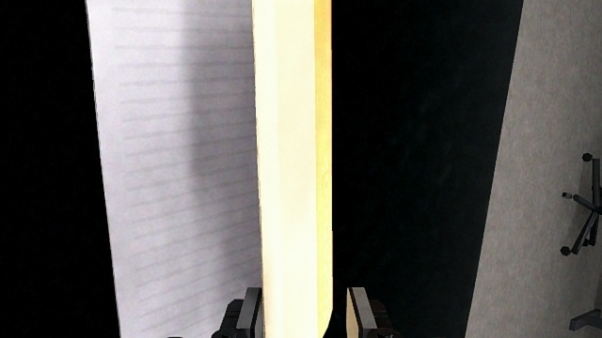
If I drew a straight line from the surface at (300, 129) to the surface at (3, 36), how long would it be?
Options: 277 millimetres | 64 millimetres | 133 millimetres | 31 millimetres
133 millimetres
If I drew a straight line from the surface at (322, 110) to the surface at (478, 186), how long would it be?
Options: 431 millimetres | 274 millimetres
274 millimetres
If I drew a straight line from the surface at (182, 157) to the surface at (307, 228), how long would it be?
Options: 54 millimetres | 38 millimetres | 76 millimetres
76 millimetres
What's the z-distance of the surface at (182, 157) from the camera?
Options: 258 millimetres | 376 millimetres | 177 millimetres | 548 millimetres
258 millimetres
Does the camera see the surface at (478, 186) from a shorter distance than the surface at (307, 228)?
Options: No | Yes
No
What's the depth of the surface at (300, 129) in this frame?
Options: 427 millimetres | 261 millimetres
261 millimetres
